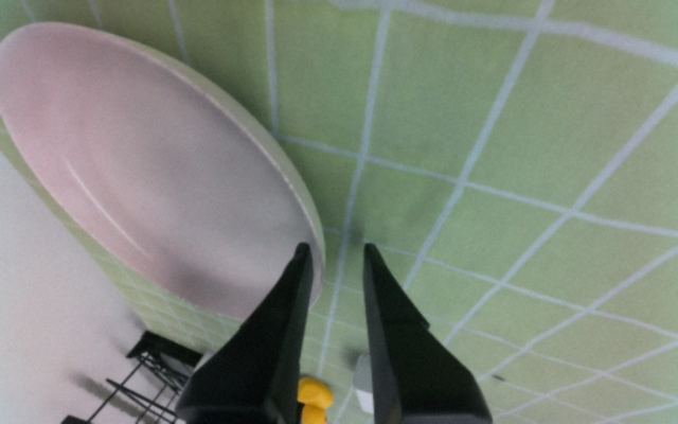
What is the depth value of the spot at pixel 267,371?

Depth: 6.1 centimeters.

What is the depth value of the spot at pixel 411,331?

Depth: 7.2 centimeters.

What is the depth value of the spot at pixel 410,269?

Depth: 13.4 centimeters.

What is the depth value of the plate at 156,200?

Depth: 16.1 centimeters.

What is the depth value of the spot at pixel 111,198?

Depth: 17.5 centimeters.

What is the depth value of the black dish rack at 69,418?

Depth: 31.7 centimeters.

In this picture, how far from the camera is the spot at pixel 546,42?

It's 6.6 centimeters away.

